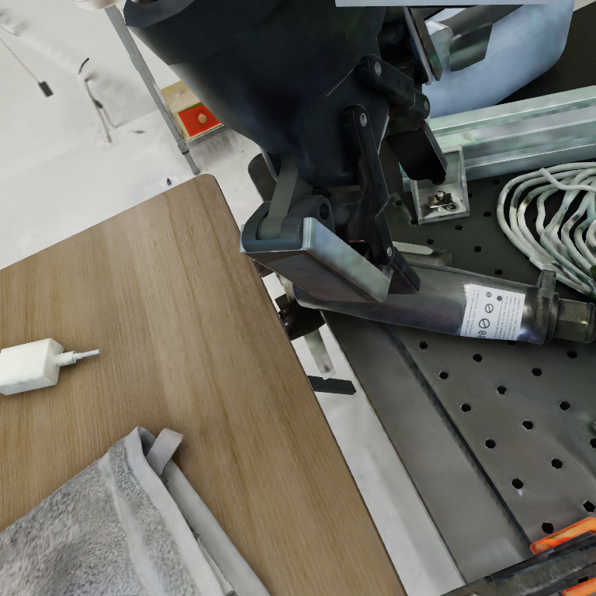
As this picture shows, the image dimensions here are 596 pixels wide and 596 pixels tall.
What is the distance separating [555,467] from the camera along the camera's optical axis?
10.94 inches

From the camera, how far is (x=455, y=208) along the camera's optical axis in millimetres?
385

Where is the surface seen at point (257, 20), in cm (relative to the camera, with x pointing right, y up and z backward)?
(-1.1, 7.4, -13.0)

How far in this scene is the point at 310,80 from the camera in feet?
0.483

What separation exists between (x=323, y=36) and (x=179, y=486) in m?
0.297

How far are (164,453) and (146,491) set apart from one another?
0.085 ft

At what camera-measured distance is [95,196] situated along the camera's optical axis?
1725mm

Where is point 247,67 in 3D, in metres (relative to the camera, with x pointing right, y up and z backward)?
(-0.015, 0.067, -0.142)

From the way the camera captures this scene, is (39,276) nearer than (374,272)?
No

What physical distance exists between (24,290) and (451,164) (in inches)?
16.54

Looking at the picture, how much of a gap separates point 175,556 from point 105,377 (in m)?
0.169

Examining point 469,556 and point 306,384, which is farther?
point 306,384

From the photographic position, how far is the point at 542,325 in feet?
0.958

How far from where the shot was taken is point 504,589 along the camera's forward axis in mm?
225

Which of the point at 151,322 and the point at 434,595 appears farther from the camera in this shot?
the point at 434,595

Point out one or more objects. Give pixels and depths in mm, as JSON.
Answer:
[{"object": "white charger", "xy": [27, 365], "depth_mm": 407}]

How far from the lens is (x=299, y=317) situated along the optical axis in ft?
1.475

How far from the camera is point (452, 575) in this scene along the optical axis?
2.853ft
